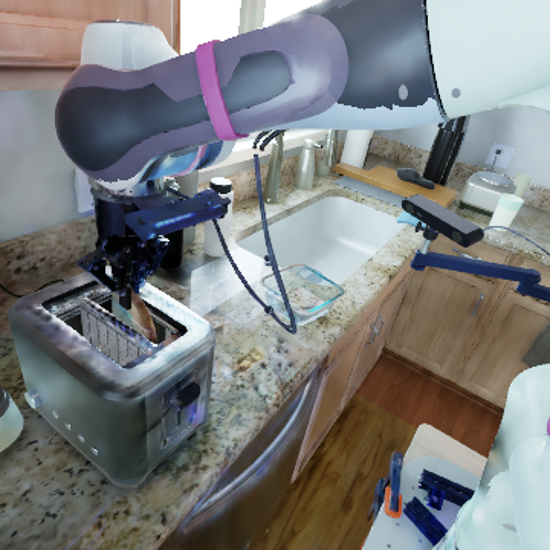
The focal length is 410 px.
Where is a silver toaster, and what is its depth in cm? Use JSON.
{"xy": [119, 420], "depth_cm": 50.0}
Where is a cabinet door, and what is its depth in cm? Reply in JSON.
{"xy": [436, 312], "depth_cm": 195.2}
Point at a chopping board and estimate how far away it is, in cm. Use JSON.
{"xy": [372, 176], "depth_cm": 187.4}
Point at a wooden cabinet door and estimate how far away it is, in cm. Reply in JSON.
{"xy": [497, 353], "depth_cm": 186.9}
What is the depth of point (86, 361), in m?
0.508
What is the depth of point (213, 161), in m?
0.428
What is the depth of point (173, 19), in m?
0.615
